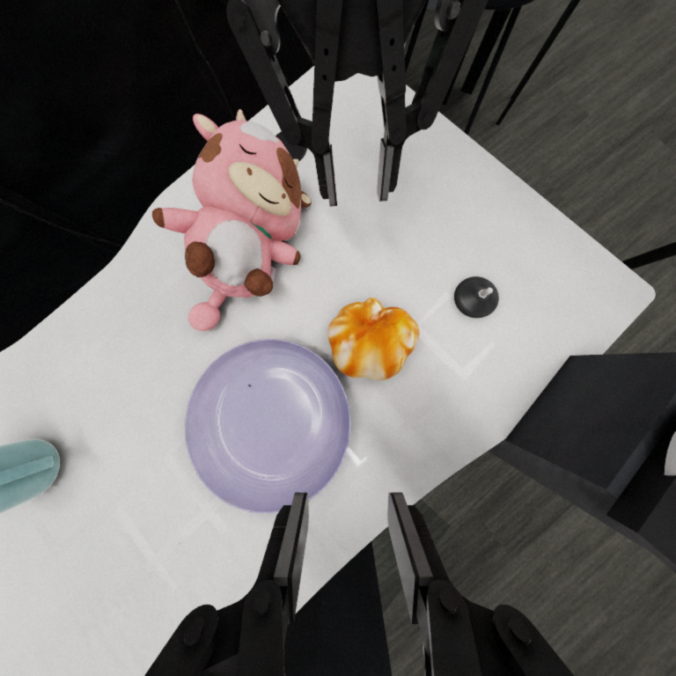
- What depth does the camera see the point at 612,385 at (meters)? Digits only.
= 0.208
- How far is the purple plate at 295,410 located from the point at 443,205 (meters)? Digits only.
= 0.352
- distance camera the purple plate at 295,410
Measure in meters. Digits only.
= 0.270
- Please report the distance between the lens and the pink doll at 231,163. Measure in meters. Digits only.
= 0.205
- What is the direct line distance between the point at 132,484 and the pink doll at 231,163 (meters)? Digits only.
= 0.400
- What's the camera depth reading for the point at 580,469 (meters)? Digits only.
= 0.182
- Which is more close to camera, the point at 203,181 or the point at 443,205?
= point at 203,181
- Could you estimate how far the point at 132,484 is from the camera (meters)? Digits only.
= 0.271
